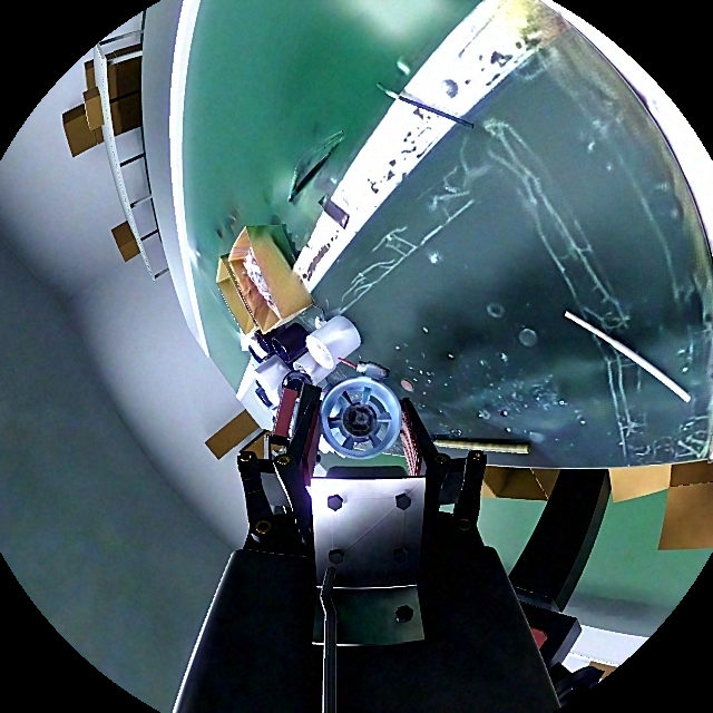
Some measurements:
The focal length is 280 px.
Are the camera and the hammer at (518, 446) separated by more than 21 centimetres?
Yes
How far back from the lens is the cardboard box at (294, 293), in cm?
Around 41.0 centimetres
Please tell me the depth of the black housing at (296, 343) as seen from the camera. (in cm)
Around 49.8 centimetres
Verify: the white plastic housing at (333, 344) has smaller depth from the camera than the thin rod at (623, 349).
No
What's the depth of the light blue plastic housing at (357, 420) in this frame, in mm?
Around 201 millimetres
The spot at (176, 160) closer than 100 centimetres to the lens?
Yes
